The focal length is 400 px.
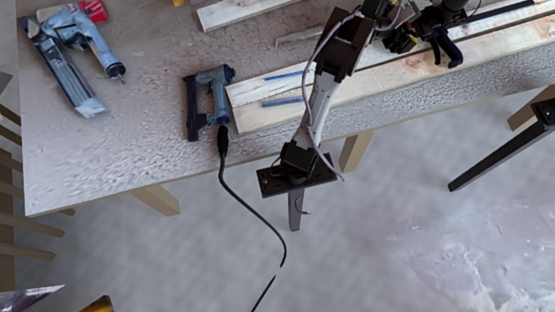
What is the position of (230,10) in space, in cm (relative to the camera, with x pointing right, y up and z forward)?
(-15.1, 46.8, 129.2)

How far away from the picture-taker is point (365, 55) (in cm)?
121.9

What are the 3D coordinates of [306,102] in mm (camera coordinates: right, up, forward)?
(63, 118, 891)

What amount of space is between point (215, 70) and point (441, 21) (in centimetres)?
64.4

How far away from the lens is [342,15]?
845 millimetres

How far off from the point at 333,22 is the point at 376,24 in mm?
323

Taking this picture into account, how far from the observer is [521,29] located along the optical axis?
1228 millimetres

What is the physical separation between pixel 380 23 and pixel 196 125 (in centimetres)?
59.2

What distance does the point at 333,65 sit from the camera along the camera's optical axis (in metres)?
0.850

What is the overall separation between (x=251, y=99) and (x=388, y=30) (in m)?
0.435

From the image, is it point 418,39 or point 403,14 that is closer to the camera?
point 403,14

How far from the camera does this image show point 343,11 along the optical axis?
0.847 metres

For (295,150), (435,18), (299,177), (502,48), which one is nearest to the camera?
(295,150)

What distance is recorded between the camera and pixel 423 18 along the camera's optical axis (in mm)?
1125

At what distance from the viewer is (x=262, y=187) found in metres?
1.087

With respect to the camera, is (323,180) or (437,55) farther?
(437,55)

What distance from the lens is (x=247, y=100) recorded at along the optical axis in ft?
3.904
